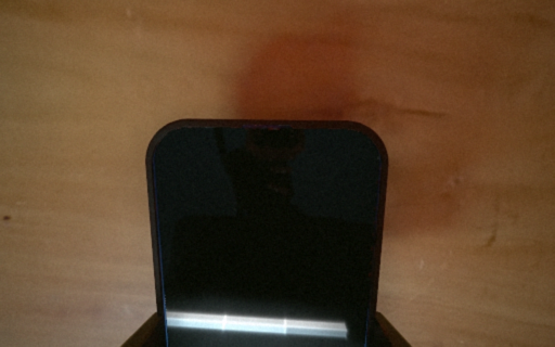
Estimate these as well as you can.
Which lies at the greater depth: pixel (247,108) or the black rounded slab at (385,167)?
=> I'd go with pixel (247,108).
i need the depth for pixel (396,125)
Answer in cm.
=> Around 11.6cm.
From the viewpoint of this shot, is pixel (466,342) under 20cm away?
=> Yes.
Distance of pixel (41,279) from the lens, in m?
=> 0.129m or so.
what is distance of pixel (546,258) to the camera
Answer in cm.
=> Its depth is about 12.4cm.
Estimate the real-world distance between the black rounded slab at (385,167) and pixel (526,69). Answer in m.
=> roughly 0.092m
